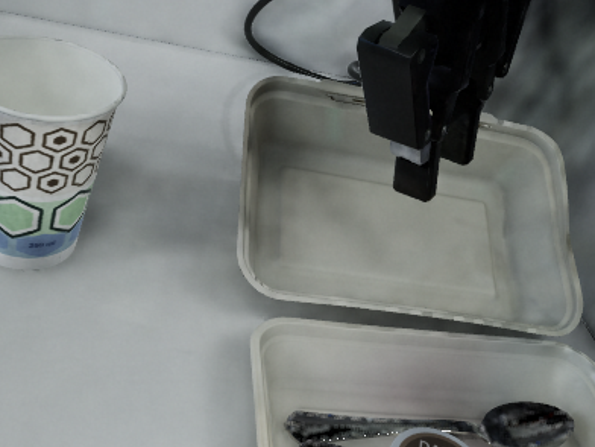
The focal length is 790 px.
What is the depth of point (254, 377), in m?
0.403
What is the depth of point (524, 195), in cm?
58.8
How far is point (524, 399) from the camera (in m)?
0.493
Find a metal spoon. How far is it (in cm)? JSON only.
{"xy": [504, 421], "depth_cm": 46.7}
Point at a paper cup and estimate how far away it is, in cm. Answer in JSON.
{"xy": [25, 163], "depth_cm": 41.1}
